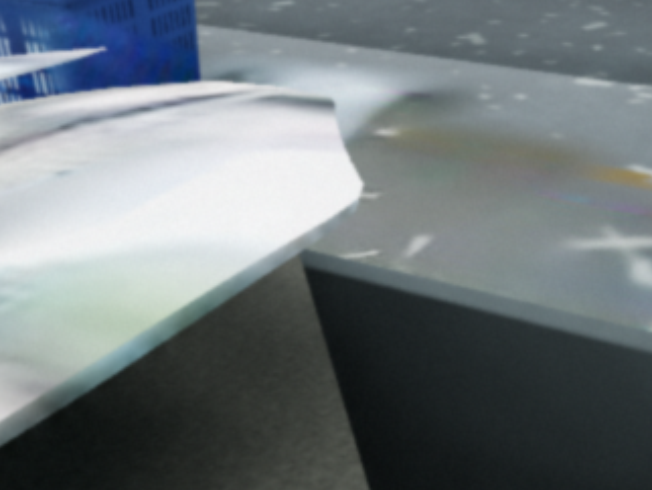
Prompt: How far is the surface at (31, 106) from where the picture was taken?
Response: It's 33.3 cm away.

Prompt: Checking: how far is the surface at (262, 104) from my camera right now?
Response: It's 29.6 cm away.

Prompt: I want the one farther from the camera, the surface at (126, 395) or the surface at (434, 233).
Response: The surface at (434, 233), it's more distant.

